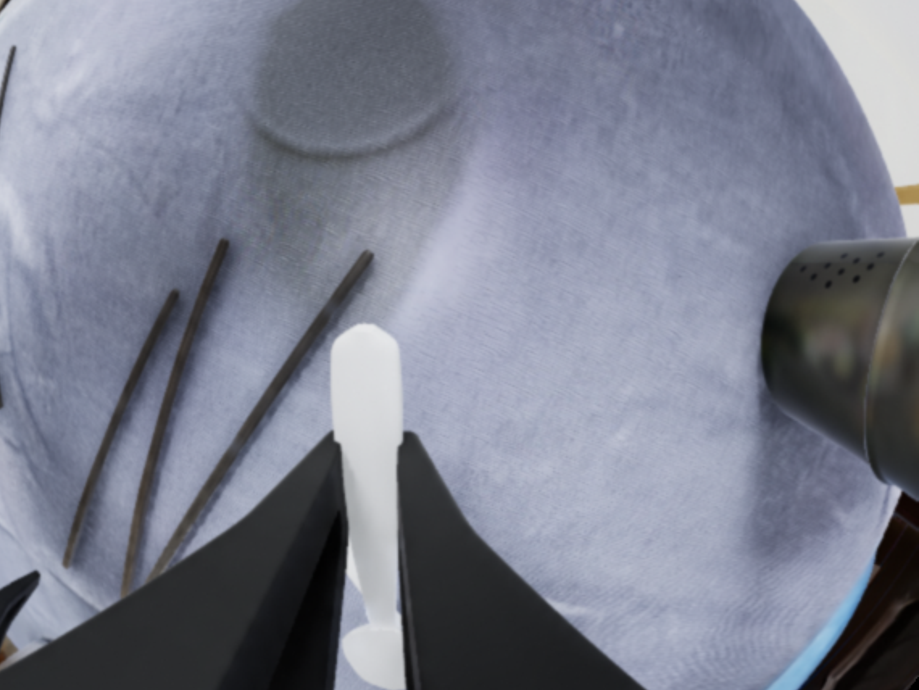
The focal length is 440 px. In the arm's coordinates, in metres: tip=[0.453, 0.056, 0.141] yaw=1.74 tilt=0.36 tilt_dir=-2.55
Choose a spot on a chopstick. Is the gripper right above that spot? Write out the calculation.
Chopstick: at (133, 552)
Going straight down, the gripper lands at: (420, 362)
Error right in the picture ≈ -0.161 m
Error up in the picture ≈ -0.121 m
Picture right, in the arm's axes = (cos(yaw), sin(yaw)) = (cos(1.74), sin(1.74)) = (-0.168, 0.986)
Picture up, in the arm's axes = (-sin(yaw), cos(yaw)) = (-0.986, -0.168)
Move = error right × picture right + error up × picture up = -0.161 × (-0.168, 0.986) + (-0.121) × (-0.986, -0.168) = (0.146, -0.138) m
Target = tip + move = (0.453, 0.056) + (0.146, -0.138) = (0.599, -0.082) m
Distance to move = √(0.146² + (-0.138)²) = 0.201 m
Lined up (within 0.02 m)? 0.201 ≥ 0.02, so no
